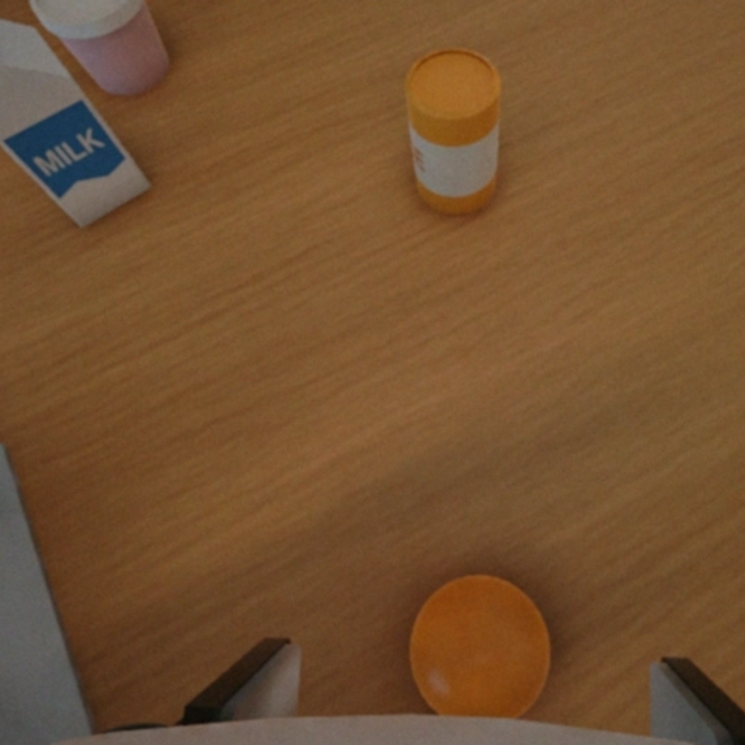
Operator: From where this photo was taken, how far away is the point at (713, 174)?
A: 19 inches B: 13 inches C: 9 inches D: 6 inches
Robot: B
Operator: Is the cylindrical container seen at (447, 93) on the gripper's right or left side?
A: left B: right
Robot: A
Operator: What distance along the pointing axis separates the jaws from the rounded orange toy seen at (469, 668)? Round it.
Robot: 2 inches
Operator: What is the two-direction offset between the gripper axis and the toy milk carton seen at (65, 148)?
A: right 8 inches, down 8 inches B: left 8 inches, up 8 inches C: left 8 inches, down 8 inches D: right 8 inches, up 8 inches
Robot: B
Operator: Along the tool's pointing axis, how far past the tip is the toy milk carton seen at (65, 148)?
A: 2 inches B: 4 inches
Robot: B
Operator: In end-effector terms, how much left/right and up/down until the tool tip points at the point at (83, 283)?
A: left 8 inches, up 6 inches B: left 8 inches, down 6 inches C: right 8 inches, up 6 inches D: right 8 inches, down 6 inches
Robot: A
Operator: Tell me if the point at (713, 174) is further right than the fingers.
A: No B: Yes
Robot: B
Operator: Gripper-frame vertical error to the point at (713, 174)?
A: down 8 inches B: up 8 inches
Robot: B
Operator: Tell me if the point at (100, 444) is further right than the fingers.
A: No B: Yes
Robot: A
